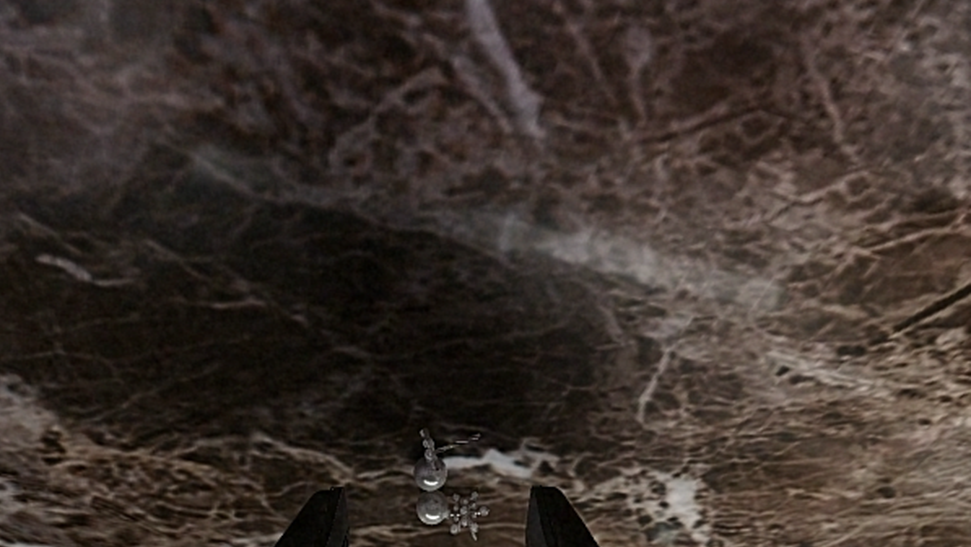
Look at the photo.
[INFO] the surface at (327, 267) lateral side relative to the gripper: left
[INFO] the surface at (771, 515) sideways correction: right: 8 cm
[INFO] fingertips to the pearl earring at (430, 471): 1 cm
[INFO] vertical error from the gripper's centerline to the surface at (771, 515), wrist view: down: 2 cm
